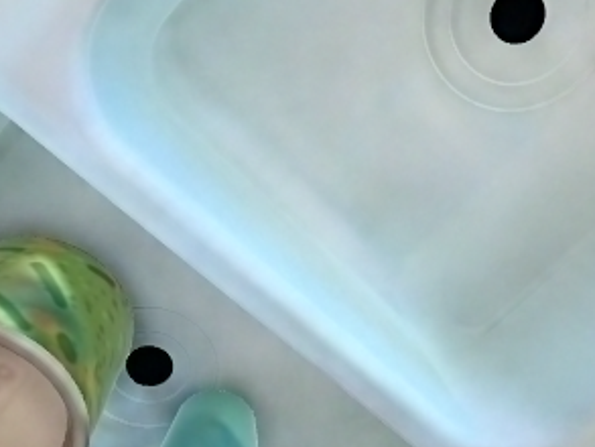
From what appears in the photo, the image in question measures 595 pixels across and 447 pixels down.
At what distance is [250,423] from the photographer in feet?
0.693

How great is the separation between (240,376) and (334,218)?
6.8 cm

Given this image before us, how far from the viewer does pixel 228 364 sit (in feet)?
0.717

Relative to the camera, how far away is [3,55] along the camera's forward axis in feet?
0.432

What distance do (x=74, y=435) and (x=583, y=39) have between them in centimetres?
19.2

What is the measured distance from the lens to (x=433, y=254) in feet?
0.698

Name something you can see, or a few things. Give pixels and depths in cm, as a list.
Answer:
- green patterned can (31, 289): 16.6 cm

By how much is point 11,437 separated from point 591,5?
0.214 metres

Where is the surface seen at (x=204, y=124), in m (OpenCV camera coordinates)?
(-0.029, -0.031, 0.188)

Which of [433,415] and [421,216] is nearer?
[433,415]

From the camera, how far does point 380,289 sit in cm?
20.6

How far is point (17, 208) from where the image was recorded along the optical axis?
0.648 feet

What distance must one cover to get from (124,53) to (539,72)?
0.132 meters

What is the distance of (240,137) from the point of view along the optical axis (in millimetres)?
194

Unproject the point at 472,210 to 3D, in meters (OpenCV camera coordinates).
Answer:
(0.062, -0.005, 0.208)

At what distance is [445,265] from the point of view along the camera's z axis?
8.43 inches

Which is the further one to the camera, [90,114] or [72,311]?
[72,311]

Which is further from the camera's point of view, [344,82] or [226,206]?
[344,82]
